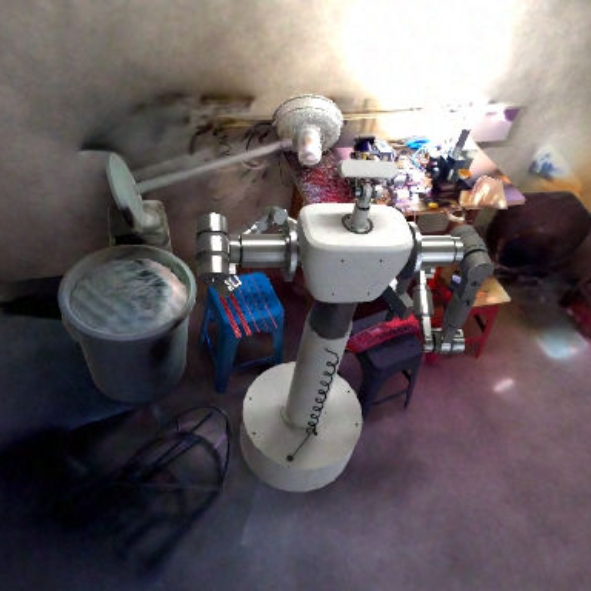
What is the distance between the camera and the blue plastic stool at column 222, row 363?
A: 4.97 m B: 2.39 m
Answer:
B
The large grey bin at column 142, row 328 width?
A: 0.25 m B: 0.50 m
Answer:
B
How far away does the large grey bin at column 142, row 328 sit from the point where this was shot?
A: 2.11 m B: 1.18 m
Answer:
A
